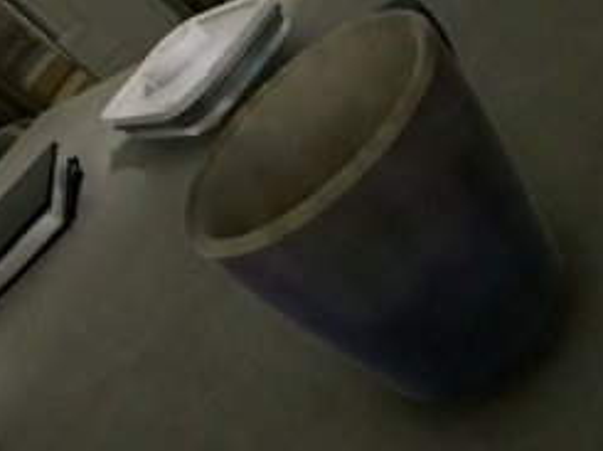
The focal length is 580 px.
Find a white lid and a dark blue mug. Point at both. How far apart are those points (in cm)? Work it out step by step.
White lid: at (230, 52), depth ≈ 32.9 cm
Dark blue mug: at (377, 257), depth ≈ 9.4 cm
Gap across the image ≈ 14.9 cm
Depth gap = 32.9 − 9.4 = 23.5 cm
Straight-line distance = √(gap across the image² + depth gap²) = √(14.9² + 23.5²) = 27.8 cm
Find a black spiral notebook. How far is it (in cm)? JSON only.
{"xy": [20, 225], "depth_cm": 41.7}
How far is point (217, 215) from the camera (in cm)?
12.3
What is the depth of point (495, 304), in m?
0.112
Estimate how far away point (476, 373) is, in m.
0.122
